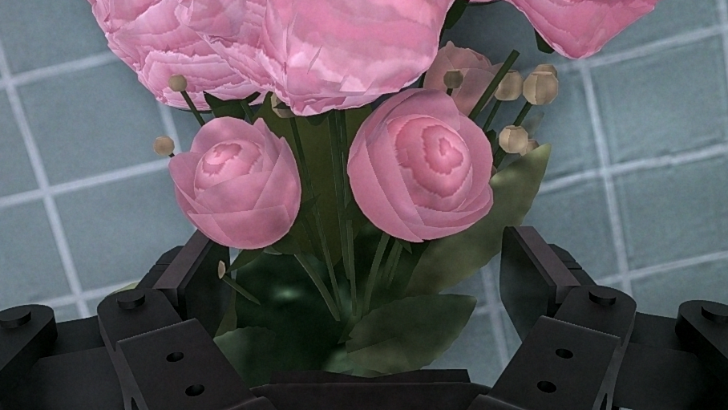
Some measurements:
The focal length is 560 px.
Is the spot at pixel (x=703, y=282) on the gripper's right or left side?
Right
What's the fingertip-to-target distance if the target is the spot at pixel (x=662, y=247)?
11.7 centimetres
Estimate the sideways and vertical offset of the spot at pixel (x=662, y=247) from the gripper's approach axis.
10.7 centimetres right, 1.7 centimetres down
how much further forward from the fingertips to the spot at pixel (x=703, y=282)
4.2 centimetres
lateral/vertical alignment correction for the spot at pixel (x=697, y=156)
11.7 centimetres right, 1.6 centimetres up
